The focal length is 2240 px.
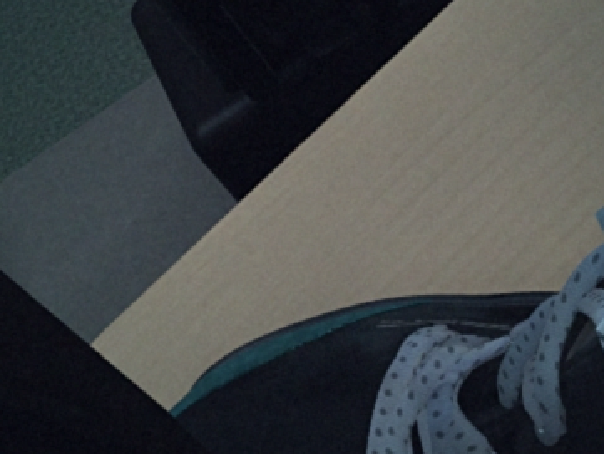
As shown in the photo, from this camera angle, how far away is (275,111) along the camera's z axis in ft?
3.484

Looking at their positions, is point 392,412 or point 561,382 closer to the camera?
point 561,382

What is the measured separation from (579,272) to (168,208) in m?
0.799

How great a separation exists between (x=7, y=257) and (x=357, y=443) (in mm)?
806

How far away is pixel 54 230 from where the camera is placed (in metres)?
1.207

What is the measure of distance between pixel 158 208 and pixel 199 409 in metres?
0.711

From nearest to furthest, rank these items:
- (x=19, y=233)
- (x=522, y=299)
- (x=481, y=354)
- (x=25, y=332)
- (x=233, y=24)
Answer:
(x=25, y=332) < (x=481, y=354) < (x=522, y=299) < (x=233, y=24) < (x=19, y=233)

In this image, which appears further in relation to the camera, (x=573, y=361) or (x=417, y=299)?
(x=417, y=299)

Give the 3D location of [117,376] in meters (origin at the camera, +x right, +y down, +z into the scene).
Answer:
(-0.028, 0.022, 0.338)

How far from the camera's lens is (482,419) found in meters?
0.407

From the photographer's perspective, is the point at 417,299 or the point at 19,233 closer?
the point at 417,299

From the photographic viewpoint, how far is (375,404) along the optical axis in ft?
1.394

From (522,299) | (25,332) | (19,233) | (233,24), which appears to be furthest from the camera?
(19,233)

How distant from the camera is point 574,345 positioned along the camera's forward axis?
0.394 m

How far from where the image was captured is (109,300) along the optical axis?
45.42 inches

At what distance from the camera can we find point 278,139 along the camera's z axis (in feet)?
3.521

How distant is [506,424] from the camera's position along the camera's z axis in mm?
397

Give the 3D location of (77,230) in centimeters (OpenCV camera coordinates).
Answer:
(-12.0, 0.2, 119.8)

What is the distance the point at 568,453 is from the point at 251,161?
703 mm

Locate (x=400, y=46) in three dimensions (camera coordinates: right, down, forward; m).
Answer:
(0.047, -0.085, 1.062)

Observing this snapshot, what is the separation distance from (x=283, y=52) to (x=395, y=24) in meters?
0.055

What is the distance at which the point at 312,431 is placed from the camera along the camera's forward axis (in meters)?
0.443

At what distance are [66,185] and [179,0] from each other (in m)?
0.245
